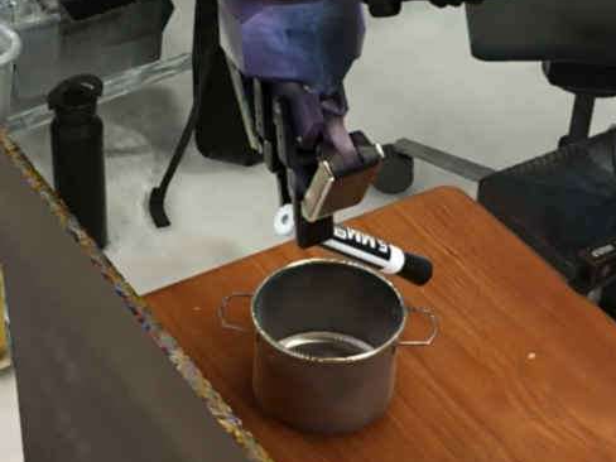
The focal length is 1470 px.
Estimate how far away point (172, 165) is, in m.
2.336
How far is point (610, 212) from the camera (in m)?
1.167
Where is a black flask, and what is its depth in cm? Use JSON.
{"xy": [86, 139], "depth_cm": 214.0}
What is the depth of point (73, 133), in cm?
213.3
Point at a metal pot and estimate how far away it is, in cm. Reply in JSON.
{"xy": [337, 307], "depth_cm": 97.4}
